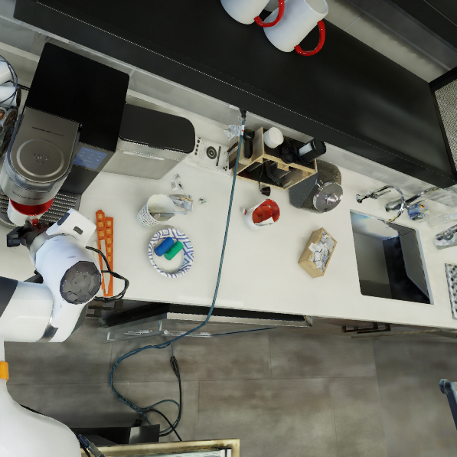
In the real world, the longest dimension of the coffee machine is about 0.36 meters.
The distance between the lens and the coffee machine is 0.88 meters.
